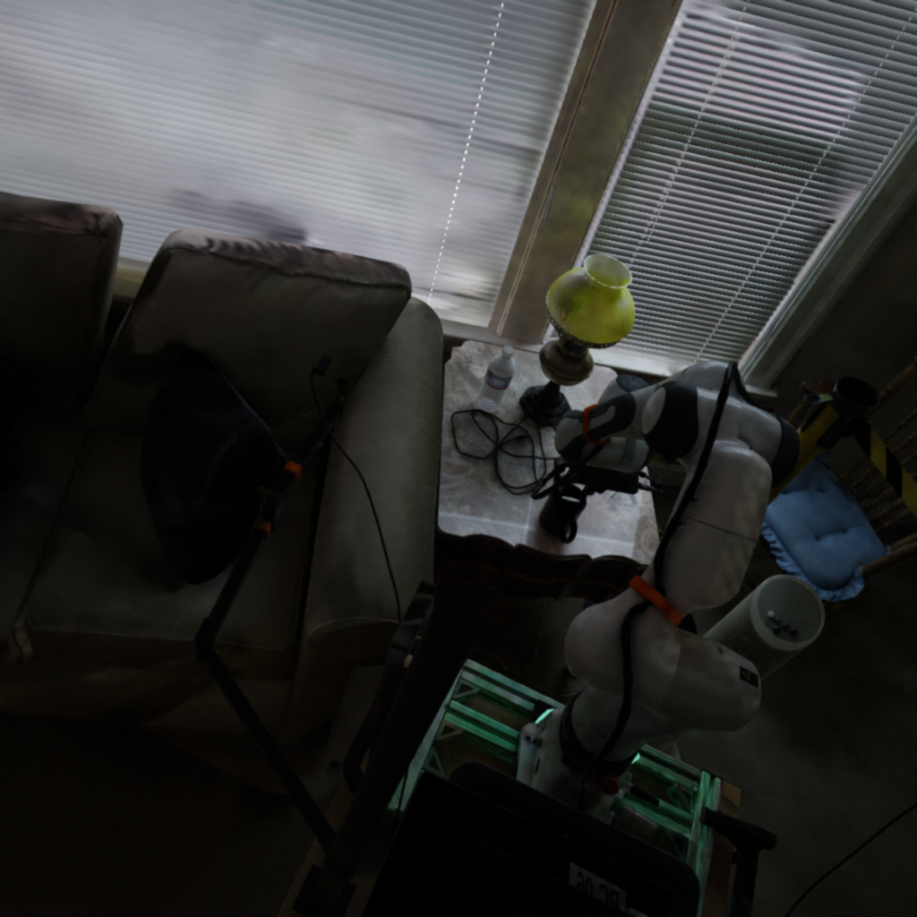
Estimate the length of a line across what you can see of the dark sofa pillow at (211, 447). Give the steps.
Physical span ≈ 34.3 cm
Opposite edges: (160, 547), (239, 393)
Apparent span = sqrt((239 - 160)^2 + (547 - 393)^2) = 173 px
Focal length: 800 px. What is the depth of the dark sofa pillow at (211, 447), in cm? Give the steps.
Distance = focal length * physical span / apparent span = 800 * 34.3 / 173 = 158.6 cm
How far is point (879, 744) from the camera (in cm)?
233.1
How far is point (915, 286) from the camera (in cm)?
211.5
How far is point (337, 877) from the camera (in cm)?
95.4
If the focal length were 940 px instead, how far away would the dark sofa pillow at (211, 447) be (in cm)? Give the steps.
Distance = focal length * physical span / apparent span = 940 * 34.3 / 173 = 186.4 cm
